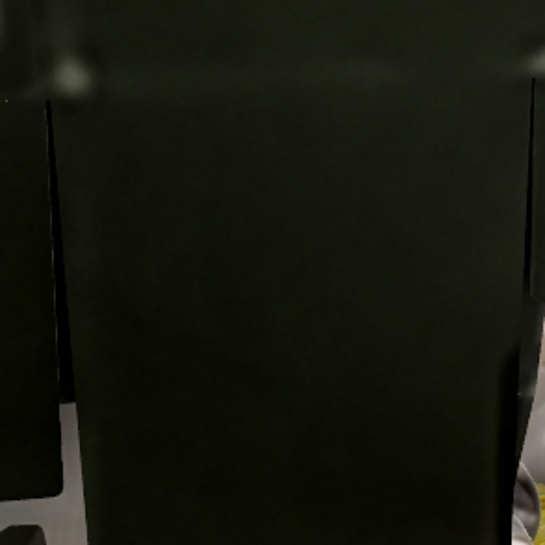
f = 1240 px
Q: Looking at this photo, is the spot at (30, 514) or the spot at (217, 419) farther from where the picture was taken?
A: the spot at (30, 514)
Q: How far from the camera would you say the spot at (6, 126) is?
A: 8.0 centimetres
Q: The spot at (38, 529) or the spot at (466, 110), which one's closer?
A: the spot at (466, 110)
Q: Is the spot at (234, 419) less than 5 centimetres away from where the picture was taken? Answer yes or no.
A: no
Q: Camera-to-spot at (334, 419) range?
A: 9.1 centimetres
